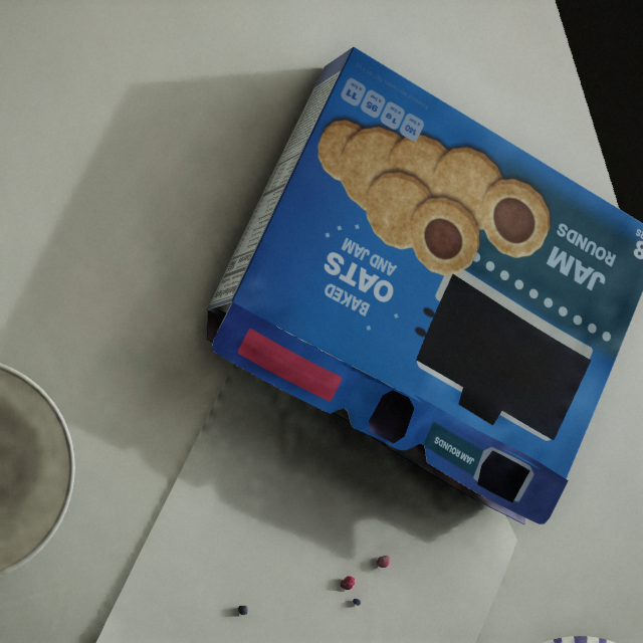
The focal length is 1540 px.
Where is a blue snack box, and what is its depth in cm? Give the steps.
Location: (506, 363)
Opposite edges: (264, 188), (606, 381)
Apparent size = sqrt((606 - 264)^2 + (381 - 188)^2) = 393 px
Actual size: about 20.2 cm
Distance = focal length * actual size / apparent size = 1540 * 20.2 / 393 = 79.2 cm
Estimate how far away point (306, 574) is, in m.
0.764
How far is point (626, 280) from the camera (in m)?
0.802
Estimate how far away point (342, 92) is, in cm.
75.4
